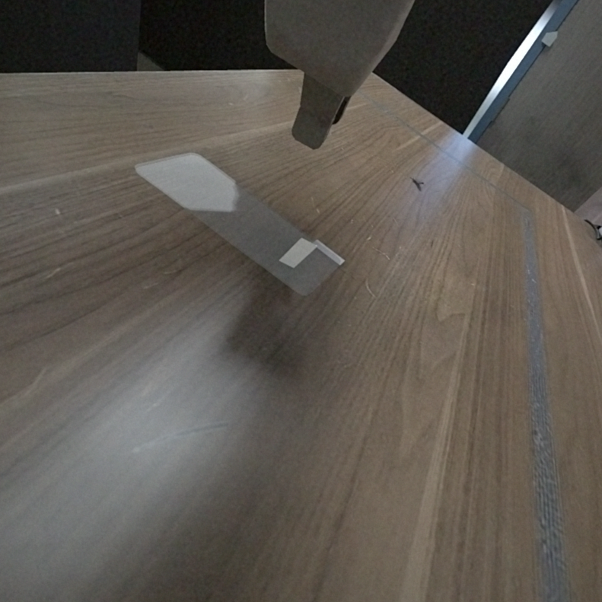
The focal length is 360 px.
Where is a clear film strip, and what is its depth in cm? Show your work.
Pixel: (205, 199)
Endpoints: (161, 158), (324, 278)
Apparent size = √((324 - 161)² + (278 - 158)²) = 202 px
True size ≈ 15.2 cm
Distance from the camera = focal length × true size / apparent size = 360 × 15.2 / 202 = 27.1 cm
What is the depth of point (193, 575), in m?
0.127
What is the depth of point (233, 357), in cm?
19.1
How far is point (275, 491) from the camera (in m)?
0.157
